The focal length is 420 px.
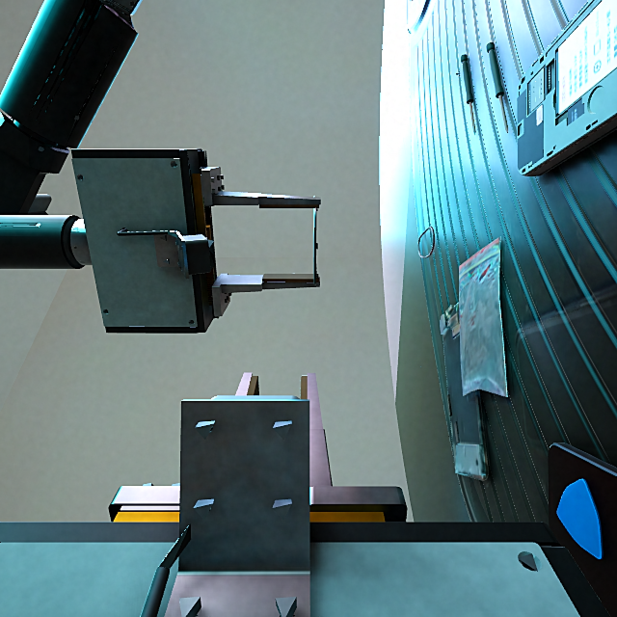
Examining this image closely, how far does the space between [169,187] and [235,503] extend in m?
0.265

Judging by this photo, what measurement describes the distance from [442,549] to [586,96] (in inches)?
7.73

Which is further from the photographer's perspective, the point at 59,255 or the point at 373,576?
the point at 59,255

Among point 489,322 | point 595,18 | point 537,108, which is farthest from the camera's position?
point 489,322

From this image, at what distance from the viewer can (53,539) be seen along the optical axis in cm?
9.5

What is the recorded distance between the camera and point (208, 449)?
3.44 inches

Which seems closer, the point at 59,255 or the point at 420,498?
the point at 59,255

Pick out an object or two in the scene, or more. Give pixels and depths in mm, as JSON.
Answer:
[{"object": "blue pick", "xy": [581, 520], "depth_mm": 188}, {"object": "screwdriver", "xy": [499, 93], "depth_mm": 286}, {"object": "silver open phone", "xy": [581, 123], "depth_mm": 188}, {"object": "clear zip bag", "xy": [480, 314], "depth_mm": 308}]

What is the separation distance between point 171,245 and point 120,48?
0.544 ft

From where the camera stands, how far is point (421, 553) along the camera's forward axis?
9.2 centimetres

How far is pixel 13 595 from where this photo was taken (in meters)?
0.083

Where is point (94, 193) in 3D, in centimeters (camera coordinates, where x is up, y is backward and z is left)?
(8.4, -30.5, 15.5)

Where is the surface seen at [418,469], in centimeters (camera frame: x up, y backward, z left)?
(-19.8, -51.5, -13.6)

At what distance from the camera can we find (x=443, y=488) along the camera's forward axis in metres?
0.418

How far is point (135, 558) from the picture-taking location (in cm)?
9.1

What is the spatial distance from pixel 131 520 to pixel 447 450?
1.181 ft

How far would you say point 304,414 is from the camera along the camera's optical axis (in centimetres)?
8.8

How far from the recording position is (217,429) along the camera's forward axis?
0.088 metres
